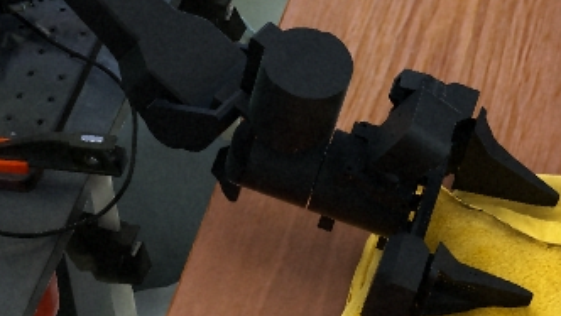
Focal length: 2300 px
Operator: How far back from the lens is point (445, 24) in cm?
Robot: 172
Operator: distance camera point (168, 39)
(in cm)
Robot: 150
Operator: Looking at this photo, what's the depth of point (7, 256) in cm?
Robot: 164
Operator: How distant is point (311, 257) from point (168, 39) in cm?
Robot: 18
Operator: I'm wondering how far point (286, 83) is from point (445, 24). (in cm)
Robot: 33
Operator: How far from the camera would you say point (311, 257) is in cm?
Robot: 156
